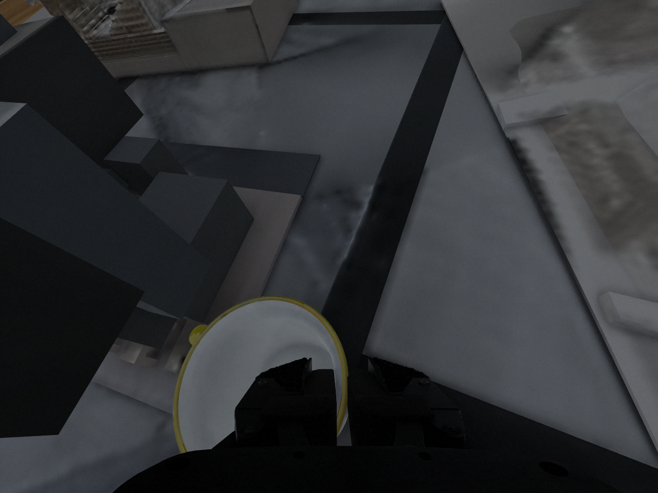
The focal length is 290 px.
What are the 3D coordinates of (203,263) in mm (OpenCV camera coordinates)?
(-97, 13, 227)

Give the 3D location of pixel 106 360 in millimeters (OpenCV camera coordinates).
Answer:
(-213, 109, 279)

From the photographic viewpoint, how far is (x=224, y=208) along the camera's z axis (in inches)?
11.09

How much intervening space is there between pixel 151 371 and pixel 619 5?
73.0 cm

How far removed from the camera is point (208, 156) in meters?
0.41

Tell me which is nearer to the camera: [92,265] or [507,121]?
[92,265]

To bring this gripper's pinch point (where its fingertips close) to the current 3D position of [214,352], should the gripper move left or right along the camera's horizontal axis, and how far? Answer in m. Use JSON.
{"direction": "left", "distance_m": 0.081}

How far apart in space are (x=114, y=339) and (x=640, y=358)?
0.34 meters

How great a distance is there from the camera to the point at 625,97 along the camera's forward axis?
0.30 m

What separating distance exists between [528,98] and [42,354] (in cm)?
47.6

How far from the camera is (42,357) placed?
0.442ft

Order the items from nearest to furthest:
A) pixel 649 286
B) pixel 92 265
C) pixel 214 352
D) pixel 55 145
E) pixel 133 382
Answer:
pixel 55 145, pixel 92 265, pixel 214 352, pixel 649 286, pixel 133 382

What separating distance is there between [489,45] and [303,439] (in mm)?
535

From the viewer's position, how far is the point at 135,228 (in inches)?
6.63

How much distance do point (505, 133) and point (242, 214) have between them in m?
0.31

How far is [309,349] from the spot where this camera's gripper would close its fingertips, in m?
0.08

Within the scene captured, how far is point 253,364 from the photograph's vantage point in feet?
0.78

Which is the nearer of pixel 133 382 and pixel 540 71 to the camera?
pixel 133 382

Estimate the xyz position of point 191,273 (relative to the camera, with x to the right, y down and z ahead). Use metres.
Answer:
(-0.102, 0.020, 0.216)

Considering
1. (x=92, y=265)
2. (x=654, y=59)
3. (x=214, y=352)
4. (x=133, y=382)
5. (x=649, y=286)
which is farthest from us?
(x=654, y=59)

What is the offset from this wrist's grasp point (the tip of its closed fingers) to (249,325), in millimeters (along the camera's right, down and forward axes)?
(-61, -26, 22)

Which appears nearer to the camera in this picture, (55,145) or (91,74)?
(55,145)

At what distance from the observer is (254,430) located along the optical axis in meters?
0.09

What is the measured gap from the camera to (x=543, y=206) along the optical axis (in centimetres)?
27.7

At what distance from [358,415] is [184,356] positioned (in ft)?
0.62

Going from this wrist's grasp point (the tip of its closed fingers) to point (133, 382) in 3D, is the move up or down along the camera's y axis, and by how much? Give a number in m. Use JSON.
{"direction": "down", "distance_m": 0.043}

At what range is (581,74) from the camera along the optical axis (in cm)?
34.3
